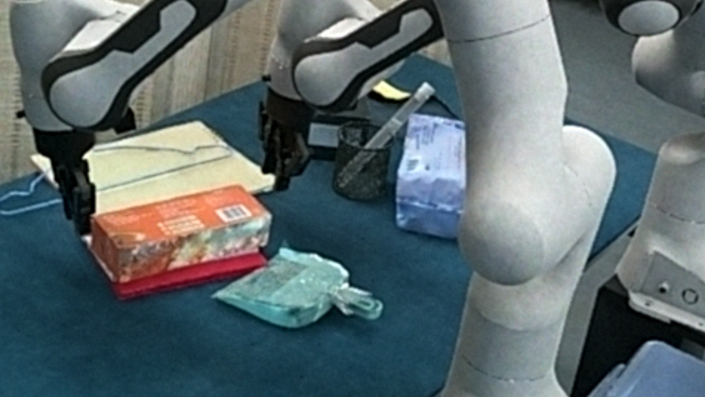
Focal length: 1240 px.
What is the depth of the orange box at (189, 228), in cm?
167.7
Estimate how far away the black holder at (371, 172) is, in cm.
199.3
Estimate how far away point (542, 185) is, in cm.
122.4
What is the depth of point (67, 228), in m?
1.74
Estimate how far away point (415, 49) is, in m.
1.49
